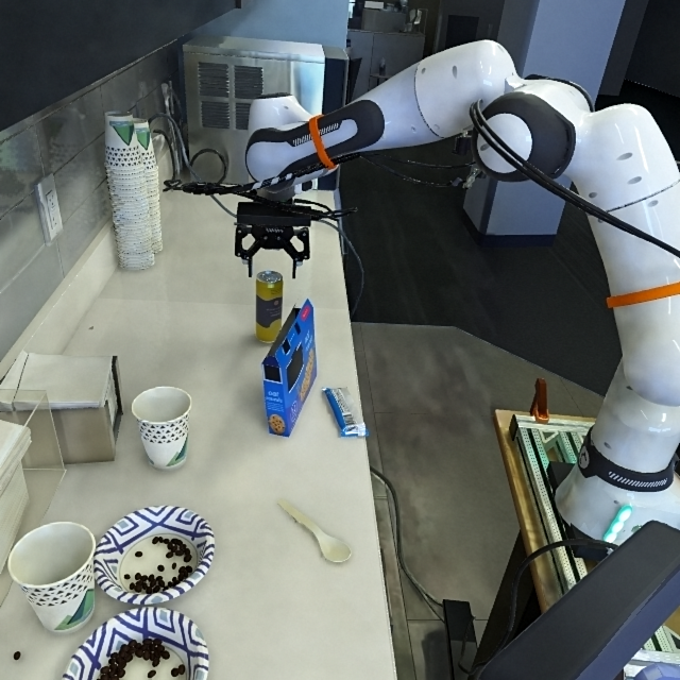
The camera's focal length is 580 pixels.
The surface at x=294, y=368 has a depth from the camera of 990 millimetres.
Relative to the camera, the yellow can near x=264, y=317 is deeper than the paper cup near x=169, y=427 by 357 millimetres.
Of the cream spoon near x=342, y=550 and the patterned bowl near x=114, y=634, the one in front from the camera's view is the patterned bowl.
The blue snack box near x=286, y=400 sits 970 millimetres from the camera.
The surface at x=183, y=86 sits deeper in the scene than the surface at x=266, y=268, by 758 millimetres.
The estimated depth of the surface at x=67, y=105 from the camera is 1181 millimetres.
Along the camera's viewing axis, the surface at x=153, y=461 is 903 millimetres out.
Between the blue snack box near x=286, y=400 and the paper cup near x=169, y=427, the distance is 200 millimetres.
